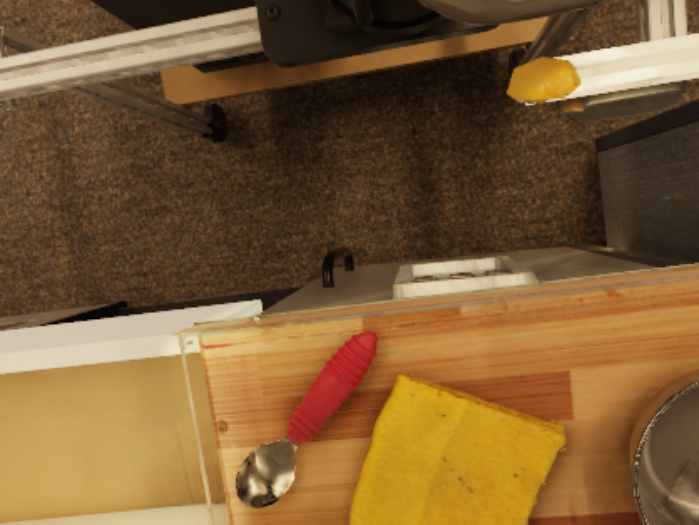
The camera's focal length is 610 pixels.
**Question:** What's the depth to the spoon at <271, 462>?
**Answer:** 0.376 m from the camera.

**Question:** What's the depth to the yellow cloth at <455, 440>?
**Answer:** 0.348 m from the camera.

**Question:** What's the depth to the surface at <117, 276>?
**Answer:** 0.940 m from the camera.

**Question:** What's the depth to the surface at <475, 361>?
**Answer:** 0.357 m from the camera.

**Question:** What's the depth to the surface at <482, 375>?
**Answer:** 0.357 m from the camera.

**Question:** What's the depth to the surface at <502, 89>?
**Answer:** 0.852 m from the camera.

